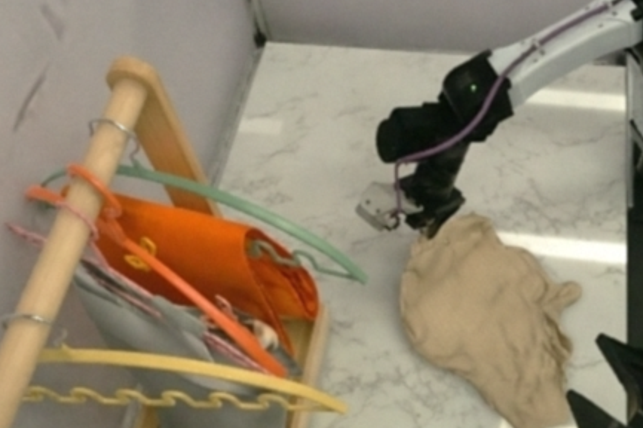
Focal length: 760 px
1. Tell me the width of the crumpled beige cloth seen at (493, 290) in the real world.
about 0.291 metres
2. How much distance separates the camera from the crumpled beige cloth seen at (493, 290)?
about 1.193 metres
